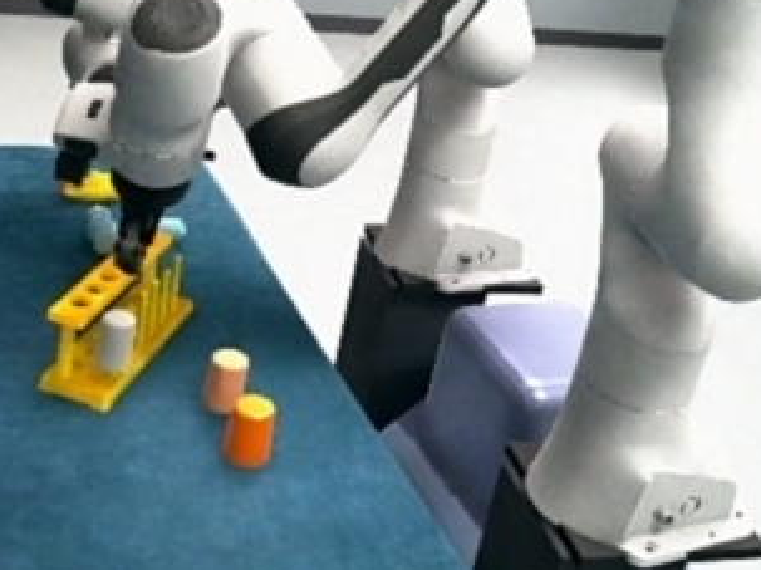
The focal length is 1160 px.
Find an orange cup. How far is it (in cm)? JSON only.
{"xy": [252, 433], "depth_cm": 109.7}
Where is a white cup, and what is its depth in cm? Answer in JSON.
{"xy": [114, 357], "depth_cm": 115.5}
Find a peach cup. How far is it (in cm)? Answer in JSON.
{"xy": [222, 390], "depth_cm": 117.1}
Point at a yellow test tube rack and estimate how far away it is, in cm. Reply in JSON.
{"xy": [71, 377], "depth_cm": 117.0}
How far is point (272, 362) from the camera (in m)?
1.286
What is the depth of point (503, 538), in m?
1.179
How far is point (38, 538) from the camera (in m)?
0.974
